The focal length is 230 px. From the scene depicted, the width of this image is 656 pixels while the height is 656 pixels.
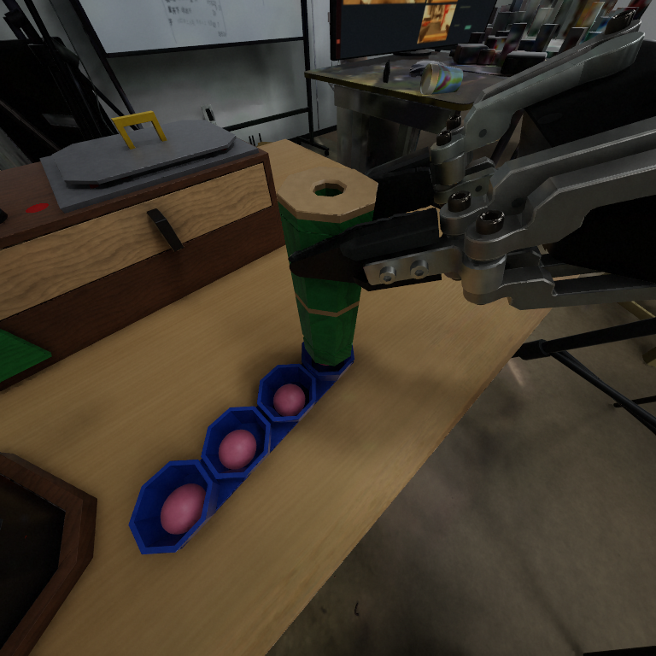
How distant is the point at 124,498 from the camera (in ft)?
0.539

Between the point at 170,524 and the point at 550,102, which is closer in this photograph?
the point at 550,102

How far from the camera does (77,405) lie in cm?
20.3

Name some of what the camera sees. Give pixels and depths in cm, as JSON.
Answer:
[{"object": "lid", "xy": [182, 138], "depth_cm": 23.7}, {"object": "green octagonal cylinder", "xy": [308, 200], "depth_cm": 8.4}, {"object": "pink ball", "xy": [234, 447], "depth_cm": 15.6}, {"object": "octagonal tray", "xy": [75, 515], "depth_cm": 14.9}]

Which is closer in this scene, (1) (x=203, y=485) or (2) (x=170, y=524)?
(2) (x=170, y=524)

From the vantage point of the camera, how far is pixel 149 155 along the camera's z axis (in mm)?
213

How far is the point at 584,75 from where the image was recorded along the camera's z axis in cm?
7.0

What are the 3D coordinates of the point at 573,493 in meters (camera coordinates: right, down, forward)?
(0.810, 0.545, 0.747)

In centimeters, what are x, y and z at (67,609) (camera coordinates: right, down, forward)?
(-15.4, 16.7, 13.4)

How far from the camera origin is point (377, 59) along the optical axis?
3.928 feet

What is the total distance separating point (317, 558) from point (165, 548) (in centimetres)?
9.0

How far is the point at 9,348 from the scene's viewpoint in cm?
19.2

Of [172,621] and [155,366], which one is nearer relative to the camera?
[172,621]

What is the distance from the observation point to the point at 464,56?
39.61 inches

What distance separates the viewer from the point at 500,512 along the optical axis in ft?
2.371

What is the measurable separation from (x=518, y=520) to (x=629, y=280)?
1.039m

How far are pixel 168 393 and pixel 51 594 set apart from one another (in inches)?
4.79

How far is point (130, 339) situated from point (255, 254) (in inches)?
6.80
